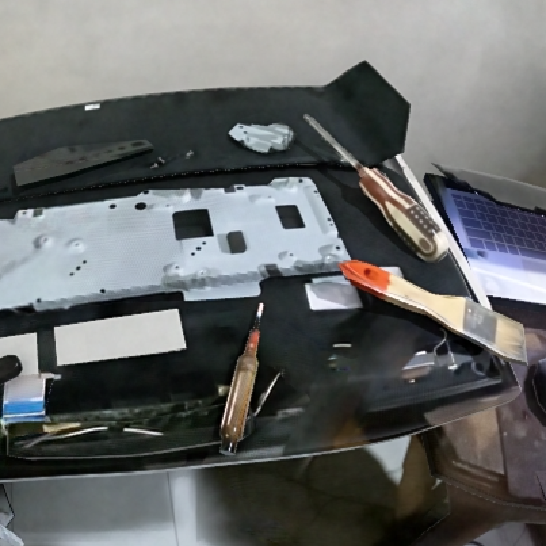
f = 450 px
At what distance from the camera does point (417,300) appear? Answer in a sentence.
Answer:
I'd estimate 33.2 centimeters.
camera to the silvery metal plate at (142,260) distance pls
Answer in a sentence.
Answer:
The camera is 33.6 centimeters from the silvery metal plate at (142,260).
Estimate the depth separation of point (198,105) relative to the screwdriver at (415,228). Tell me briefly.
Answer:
Looks like 12.3 centimeters.
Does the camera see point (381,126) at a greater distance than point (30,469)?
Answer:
yes
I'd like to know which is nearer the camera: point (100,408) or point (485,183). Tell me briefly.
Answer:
Looks like point (100,408).
